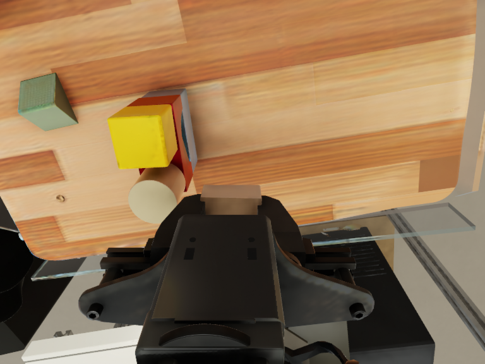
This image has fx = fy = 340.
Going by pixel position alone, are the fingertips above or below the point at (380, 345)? In the image, the fingertips are above the point at (380, 345).
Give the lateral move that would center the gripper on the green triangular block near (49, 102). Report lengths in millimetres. With respect to the gripper tips, the lateral displacement of the green triangular block near (49, 102) is 134 mm left.
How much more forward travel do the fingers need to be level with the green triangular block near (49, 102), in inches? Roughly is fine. The gripper's remaining advance to be level with the green triangular block near (49, 102) is 4 in.
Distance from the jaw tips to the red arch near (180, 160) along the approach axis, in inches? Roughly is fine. Depth-wise, along the approach, the red arch near (180, 160) lies in front of the fingers by 2 in.
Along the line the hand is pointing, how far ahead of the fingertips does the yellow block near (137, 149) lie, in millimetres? In the pointing direction, the distance still to close between the jaws and the yellow block near (137, 149) is 21 mm.
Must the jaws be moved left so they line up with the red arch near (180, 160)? yes
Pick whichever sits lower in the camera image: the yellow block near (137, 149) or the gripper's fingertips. The gripper's fingertips are lower in the camera image.
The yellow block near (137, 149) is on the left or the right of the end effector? Relative to the gripper, the yellow block near (137, 149) is on the left.
